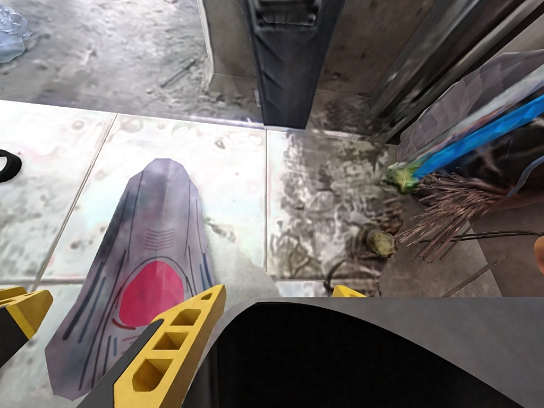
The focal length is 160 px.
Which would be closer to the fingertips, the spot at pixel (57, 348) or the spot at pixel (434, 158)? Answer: The spot at pixel (57, 348).
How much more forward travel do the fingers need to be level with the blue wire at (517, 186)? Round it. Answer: About 17cm.
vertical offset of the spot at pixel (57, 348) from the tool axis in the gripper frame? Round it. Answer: Down: 12cm.
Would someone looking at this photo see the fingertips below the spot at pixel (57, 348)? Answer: No.
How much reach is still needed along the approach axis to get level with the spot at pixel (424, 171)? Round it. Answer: About 28cm.
